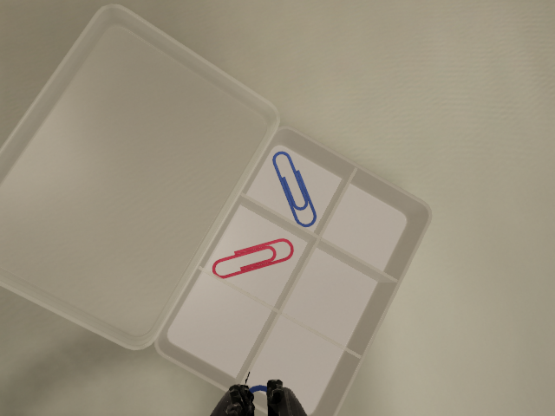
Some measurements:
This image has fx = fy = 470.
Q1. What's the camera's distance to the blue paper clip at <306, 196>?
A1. 15.9 centimetres.

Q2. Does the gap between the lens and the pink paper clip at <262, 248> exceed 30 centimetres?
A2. No.

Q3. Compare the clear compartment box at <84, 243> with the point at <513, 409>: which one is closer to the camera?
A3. The clear compartment box at <84, 243>.

